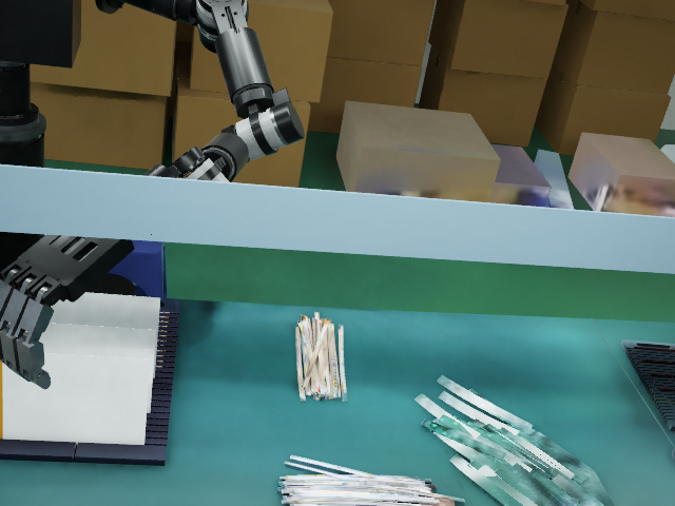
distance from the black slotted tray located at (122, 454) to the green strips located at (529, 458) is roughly 0.70 m
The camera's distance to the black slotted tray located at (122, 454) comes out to 1.43 m.
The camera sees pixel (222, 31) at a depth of 1.68 m.
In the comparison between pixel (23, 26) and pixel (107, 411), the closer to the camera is pixel (107, 411).
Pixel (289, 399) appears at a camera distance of 1.63 m.
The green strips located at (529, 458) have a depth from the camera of 1.56 m.
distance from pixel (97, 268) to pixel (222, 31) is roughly 0.64 m
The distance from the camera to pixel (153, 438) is 1.47 m.
